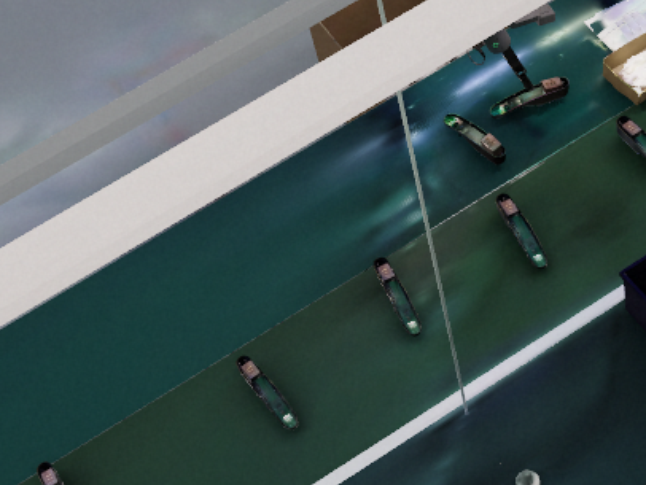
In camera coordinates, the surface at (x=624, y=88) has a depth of 3.15 m.
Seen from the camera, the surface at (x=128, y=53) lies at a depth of 4.62 m.
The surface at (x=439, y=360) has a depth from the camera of 2.88 m.
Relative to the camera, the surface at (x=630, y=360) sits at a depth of 2.79 m.
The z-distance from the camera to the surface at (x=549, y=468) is 2.69 m.
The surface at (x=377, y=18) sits 4.14 m from the camera.
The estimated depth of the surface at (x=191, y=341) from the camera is 3.02 m.
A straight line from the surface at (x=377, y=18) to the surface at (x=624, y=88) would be 1.19 m long.
